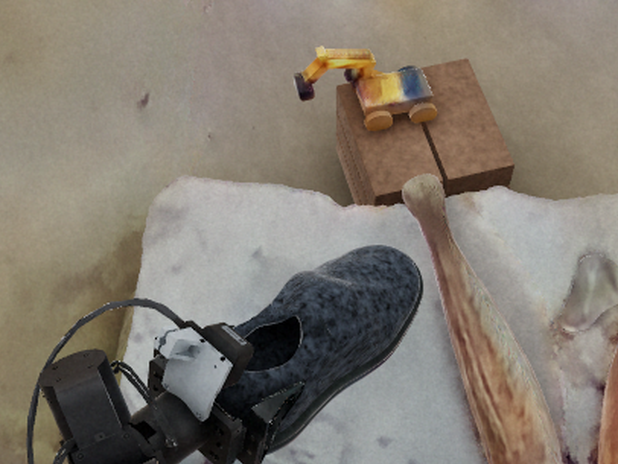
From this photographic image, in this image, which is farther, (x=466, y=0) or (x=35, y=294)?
(x=466, y=0)

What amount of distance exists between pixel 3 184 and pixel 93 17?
0.390m

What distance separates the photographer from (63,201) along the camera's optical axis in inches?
70.98

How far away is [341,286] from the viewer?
103.5 centimetres

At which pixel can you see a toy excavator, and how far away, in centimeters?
[410, 81], 165.6 centimeters

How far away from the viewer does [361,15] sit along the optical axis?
2.004 m

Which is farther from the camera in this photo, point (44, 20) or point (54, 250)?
point (44, 20)

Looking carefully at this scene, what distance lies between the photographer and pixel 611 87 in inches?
74.68

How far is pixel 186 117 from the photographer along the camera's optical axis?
1888 millimetres

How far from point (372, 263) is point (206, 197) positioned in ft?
1.189

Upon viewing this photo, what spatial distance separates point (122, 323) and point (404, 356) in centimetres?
57.0

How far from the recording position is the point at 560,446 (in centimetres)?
120.8

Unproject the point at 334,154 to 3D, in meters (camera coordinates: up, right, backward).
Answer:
(0.131, 0.043, -1.838)

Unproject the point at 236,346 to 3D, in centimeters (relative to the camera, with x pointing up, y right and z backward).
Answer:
(-9.3, -5.9, -89.2)

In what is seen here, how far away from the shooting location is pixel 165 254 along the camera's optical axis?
1.349m

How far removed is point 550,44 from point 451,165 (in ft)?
1.521

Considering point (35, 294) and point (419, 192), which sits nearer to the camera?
point (419, 192)

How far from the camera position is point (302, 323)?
39.78 inches
